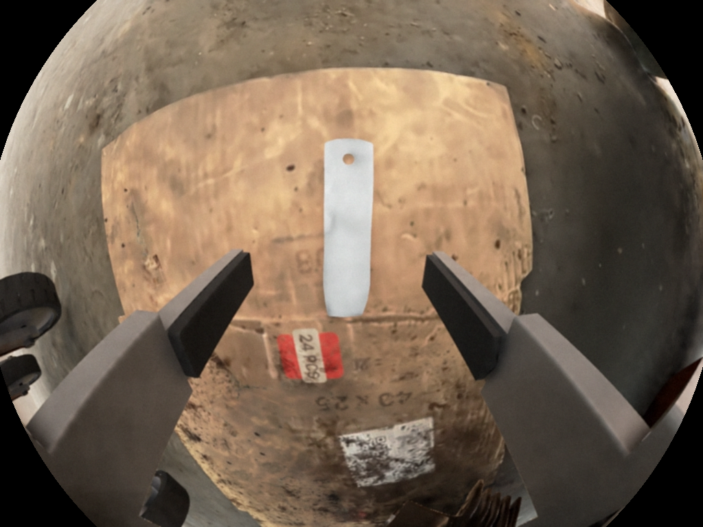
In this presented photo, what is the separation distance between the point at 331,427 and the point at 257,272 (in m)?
0.148

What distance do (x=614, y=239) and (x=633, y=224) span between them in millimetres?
58

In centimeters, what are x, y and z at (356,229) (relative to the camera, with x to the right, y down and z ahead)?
(0.3, -2.2, 16.5)

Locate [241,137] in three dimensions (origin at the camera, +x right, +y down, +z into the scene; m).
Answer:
(-0.079, -0.091, 0.155)

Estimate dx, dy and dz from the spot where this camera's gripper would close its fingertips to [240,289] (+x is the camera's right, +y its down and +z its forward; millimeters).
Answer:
(-28, 6, -12)

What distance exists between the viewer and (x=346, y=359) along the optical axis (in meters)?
0.177

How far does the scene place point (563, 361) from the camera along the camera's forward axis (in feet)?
0.086

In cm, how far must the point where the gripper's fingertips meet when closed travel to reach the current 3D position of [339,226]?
8.5

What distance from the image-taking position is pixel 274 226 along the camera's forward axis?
16.6cm

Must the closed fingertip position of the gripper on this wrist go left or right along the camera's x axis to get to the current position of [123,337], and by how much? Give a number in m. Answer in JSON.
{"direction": "left", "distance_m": 0.032}

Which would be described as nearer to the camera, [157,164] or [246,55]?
[157,164]

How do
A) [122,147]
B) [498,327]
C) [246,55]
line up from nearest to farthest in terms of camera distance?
1. [498,327]
2. [122,147]
3. [246,55]

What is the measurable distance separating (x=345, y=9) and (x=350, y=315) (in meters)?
0.300

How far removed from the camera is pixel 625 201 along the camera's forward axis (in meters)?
0.169

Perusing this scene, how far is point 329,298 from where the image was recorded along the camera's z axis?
0.170m

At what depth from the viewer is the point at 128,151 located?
0.146m

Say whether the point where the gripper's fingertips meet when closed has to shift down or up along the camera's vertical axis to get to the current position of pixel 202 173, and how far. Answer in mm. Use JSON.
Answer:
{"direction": "up", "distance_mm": 69}

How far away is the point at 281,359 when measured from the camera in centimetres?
18.2

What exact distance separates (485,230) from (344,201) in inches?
4.27

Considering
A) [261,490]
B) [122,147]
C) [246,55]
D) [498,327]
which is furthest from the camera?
[261,490]

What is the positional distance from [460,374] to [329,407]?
0.112 metres

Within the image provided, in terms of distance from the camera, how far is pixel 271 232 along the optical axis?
0.545 feet

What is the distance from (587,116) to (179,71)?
46.7 centimetres

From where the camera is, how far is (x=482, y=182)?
17.0 centimetres

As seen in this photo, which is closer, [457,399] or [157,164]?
[157,164]

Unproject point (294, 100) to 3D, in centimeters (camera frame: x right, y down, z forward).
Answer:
(-4.1, -11.8, 15.3)
